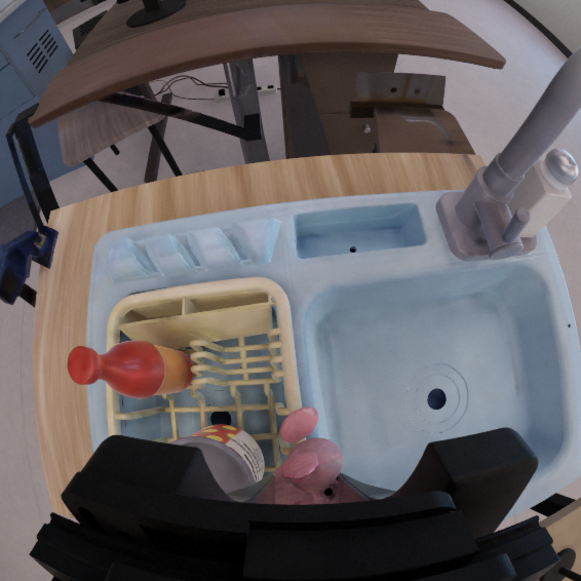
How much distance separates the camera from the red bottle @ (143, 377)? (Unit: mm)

143 mm

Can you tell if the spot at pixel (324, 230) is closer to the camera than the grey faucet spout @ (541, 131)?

no

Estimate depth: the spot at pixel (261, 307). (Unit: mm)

190 mm

